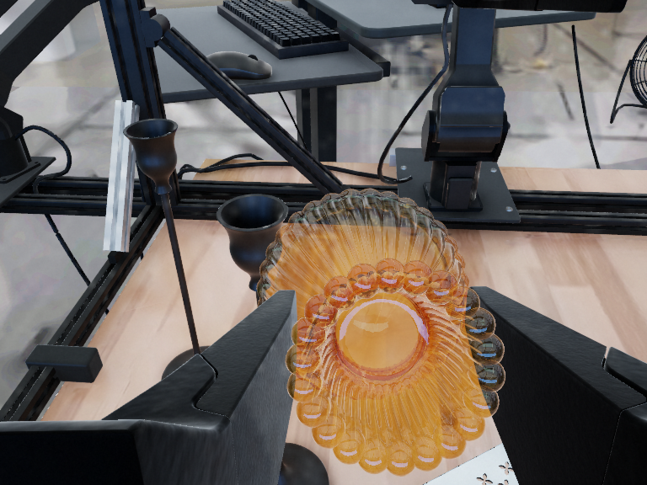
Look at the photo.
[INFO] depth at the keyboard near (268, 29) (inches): 38.7
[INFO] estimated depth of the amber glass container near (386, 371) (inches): 4.5
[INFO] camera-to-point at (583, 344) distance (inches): 3.1
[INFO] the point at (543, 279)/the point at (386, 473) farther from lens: point at (543, 279)
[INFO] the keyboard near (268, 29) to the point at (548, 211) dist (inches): 24.4
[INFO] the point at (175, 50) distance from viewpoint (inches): 22.1
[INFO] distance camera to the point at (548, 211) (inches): 25.4
